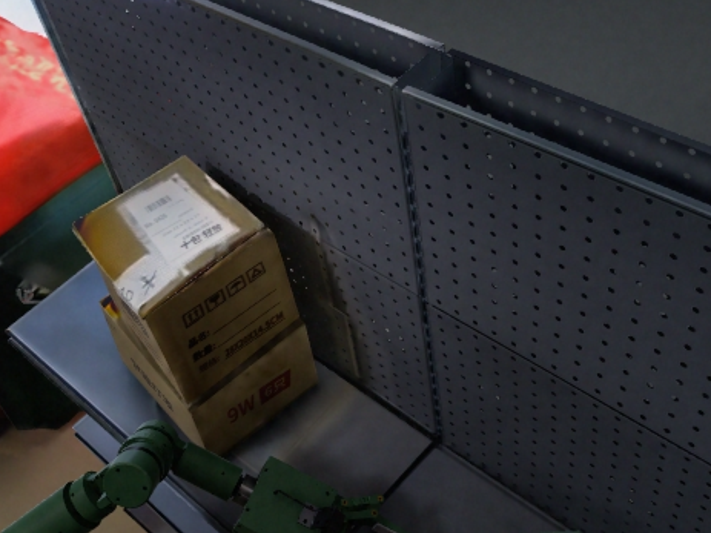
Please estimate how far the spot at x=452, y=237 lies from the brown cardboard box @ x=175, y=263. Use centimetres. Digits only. 33.9
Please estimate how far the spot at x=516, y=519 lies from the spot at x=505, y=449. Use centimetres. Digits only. 9.2
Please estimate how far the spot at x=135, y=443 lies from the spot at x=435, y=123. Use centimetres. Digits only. 50.2
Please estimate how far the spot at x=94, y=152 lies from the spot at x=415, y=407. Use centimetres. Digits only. 129.8
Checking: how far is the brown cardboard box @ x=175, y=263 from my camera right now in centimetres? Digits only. 107.5
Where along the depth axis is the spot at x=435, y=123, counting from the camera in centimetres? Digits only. 83.5
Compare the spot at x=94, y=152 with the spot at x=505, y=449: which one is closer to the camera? spot at x=505, y=449
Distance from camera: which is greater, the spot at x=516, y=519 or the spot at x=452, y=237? spot at x=516, y=519
